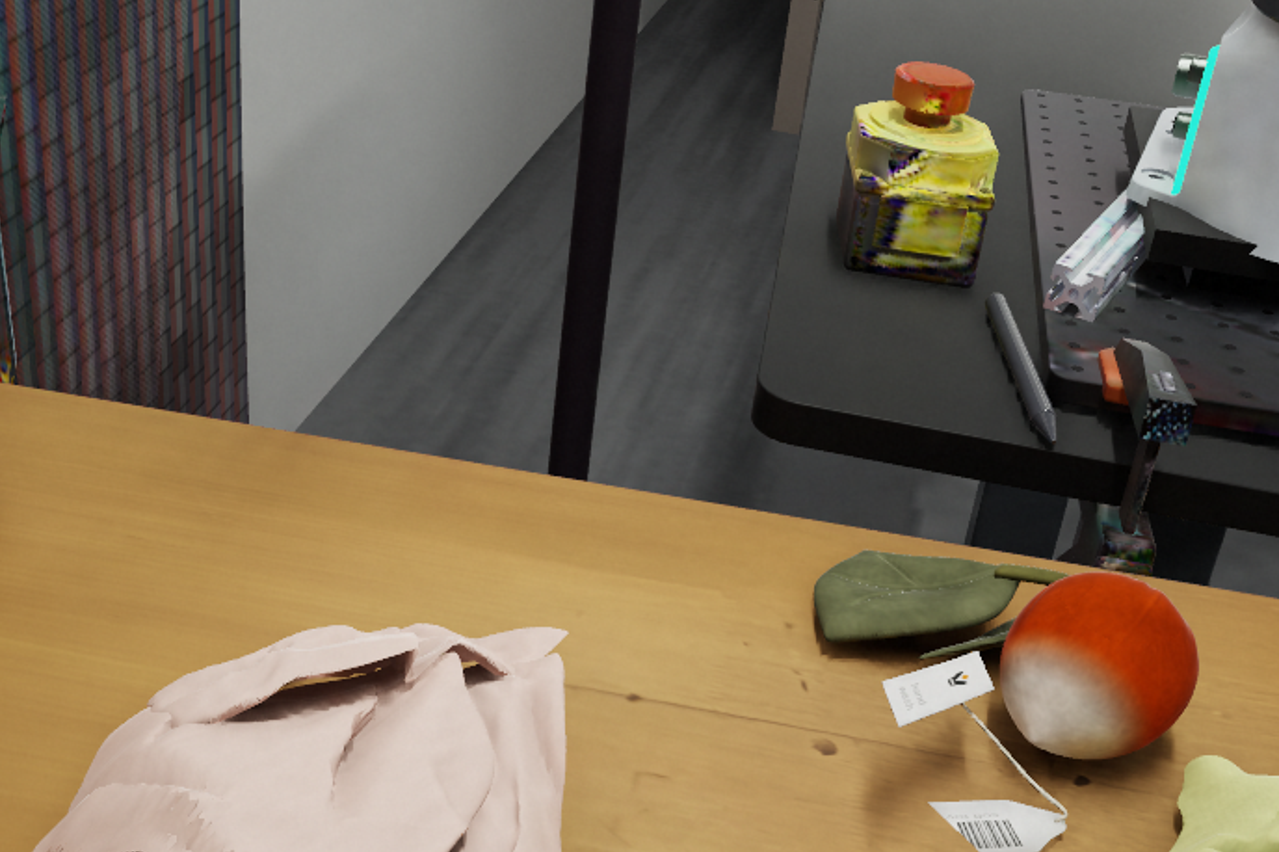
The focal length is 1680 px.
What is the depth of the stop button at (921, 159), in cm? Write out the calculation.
Physical span ~ 11.1 cm
Opposite edges: (906, 278), (934, 63)
Apparent span = sqrt((934 - 906)**2 + (278 - 63)**2) = 217 px
Distance = focal length * physical span / apparent span = 1680 * 11.1 / 217 = 85.9 cm
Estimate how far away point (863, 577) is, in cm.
67.4
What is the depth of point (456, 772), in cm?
49.8
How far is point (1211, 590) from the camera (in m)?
0.702
